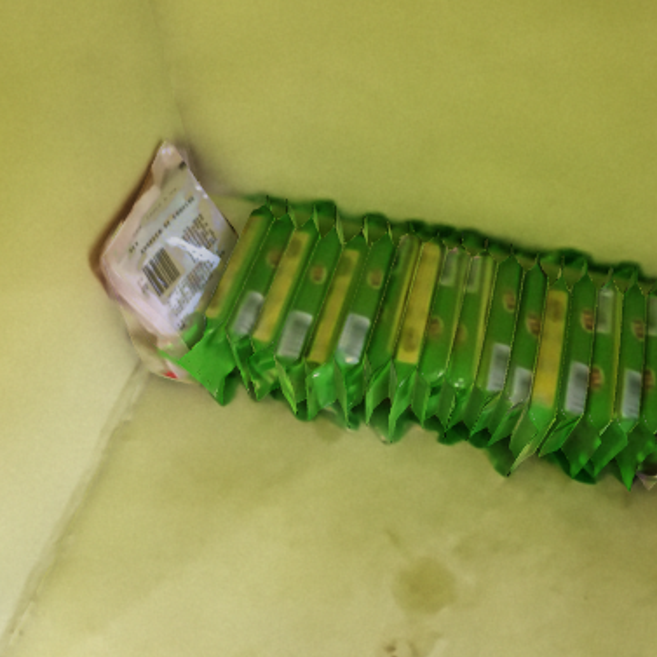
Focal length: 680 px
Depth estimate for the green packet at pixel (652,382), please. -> 32.1 cm
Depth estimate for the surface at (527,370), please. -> 33.0 cm
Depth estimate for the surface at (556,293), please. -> 35.1 cm
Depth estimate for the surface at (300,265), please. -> 36.9 cm
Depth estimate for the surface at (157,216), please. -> 34.8 cm
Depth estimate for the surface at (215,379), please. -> 37.7 cm
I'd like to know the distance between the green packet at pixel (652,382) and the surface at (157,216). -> 27.1 cm
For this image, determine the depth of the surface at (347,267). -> 36.7 cm
